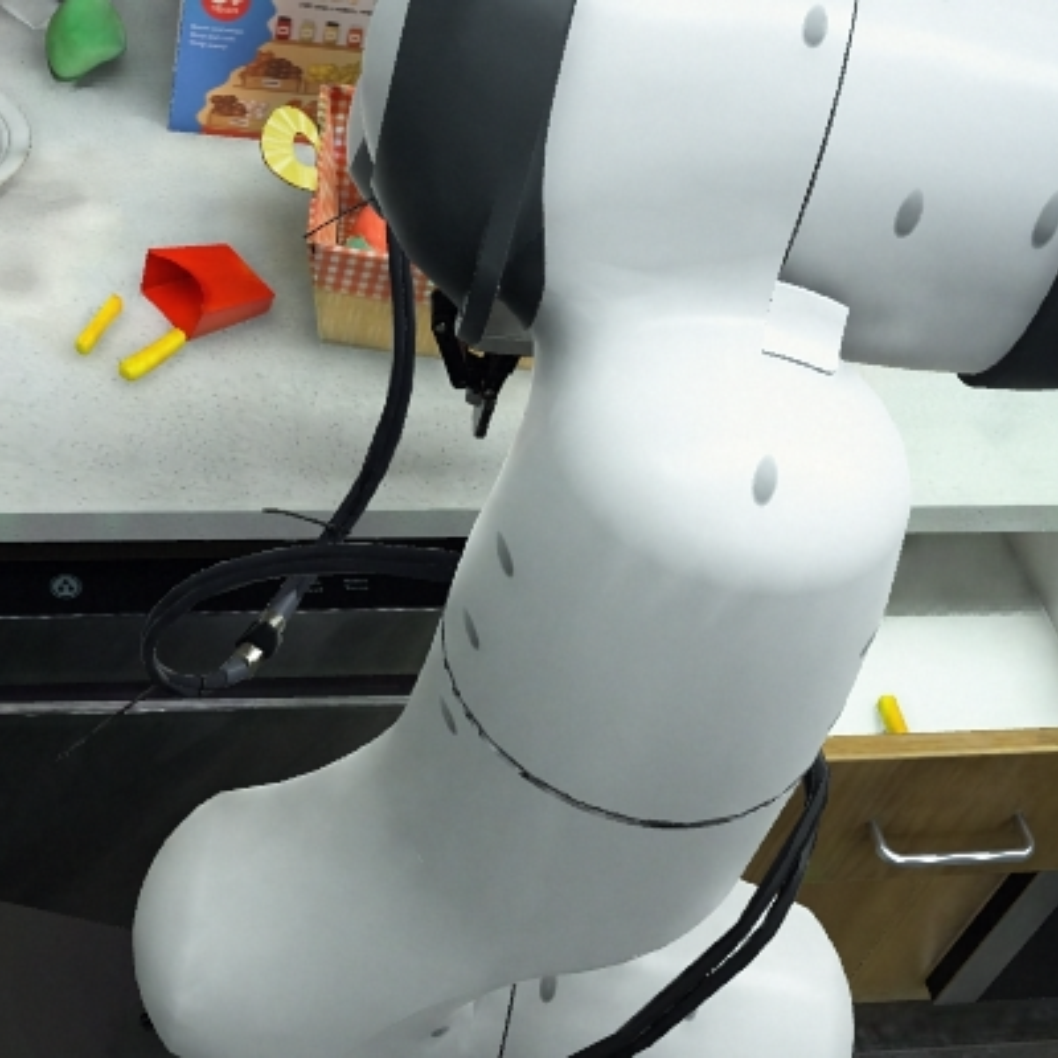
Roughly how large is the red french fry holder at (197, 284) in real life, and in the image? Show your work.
Real size ≈ 6.8 cm
Opposite edges: (166, 248), (235, 322)
Apparent size = √((235 - 166)² + (322 - 248)²) = 101 px
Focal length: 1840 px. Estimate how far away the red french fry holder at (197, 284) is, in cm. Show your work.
Depth = focal length · real size / apparent size = 1840 · 6.8 / 101 = 123.9 cm
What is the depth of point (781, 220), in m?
0.434
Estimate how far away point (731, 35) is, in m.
0.425
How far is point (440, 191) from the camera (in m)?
0.450
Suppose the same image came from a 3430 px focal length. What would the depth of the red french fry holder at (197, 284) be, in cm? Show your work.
Depth = focal length · real size / apparent size = 3430 · 6.8 / 101 = 230.9 cm
